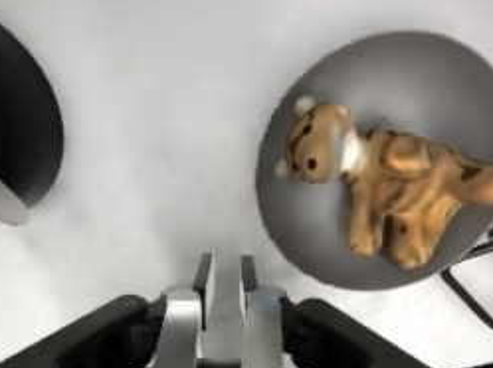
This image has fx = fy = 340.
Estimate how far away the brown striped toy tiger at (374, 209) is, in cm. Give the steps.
True size ≈ 8.6 cm
Edge pixels: (356, 254), (408, 132)
Apparent size = √((408 - 356)² + (254 - 132)²) = 133 px
Depth = focal length · true size / apparent size = 340 · 8.6 / 133 = 22.0 cm
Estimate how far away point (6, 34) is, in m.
0.242
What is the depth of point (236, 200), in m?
0.295
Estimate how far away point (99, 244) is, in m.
0.308
